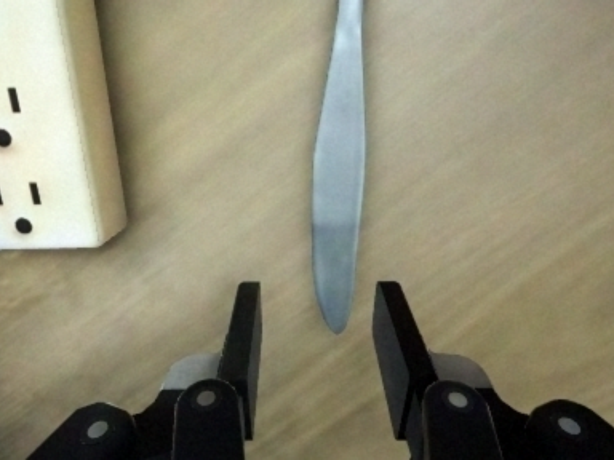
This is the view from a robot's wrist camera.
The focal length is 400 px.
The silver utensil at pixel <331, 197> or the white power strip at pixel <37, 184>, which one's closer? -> white power strip
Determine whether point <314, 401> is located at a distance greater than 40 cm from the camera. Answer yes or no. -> no
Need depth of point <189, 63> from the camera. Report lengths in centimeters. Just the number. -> 14.3
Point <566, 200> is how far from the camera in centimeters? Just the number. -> 16.3
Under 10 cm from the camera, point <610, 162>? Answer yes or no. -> no
